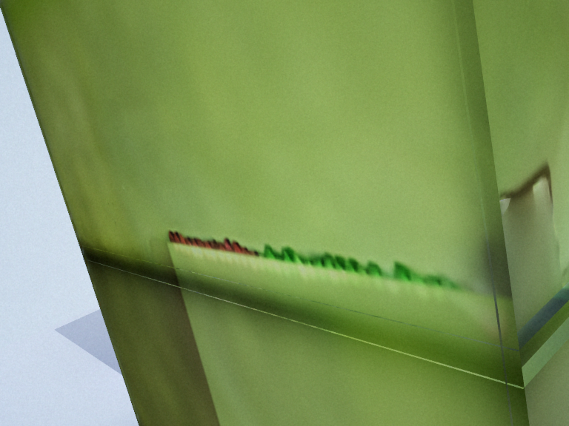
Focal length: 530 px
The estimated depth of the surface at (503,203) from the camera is 15 in.
